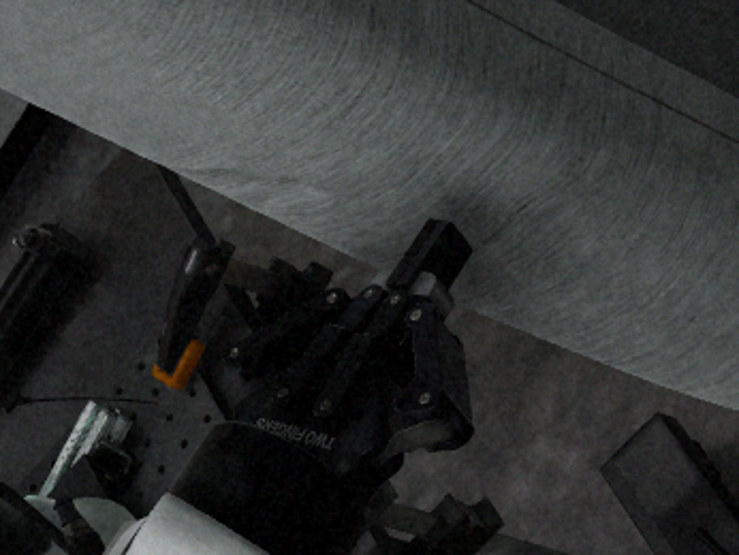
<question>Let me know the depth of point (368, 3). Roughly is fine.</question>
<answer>44 in</answer>
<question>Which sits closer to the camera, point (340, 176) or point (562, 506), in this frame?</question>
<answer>point (340, 176)</answer>
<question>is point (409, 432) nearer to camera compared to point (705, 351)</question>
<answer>yes</answer>
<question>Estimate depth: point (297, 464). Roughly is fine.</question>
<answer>43 in</answer>
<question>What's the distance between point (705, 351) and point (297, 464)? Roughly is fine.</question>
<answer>13 in</answer>
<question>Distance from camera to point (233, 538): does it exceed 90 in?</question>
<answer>no</answer>
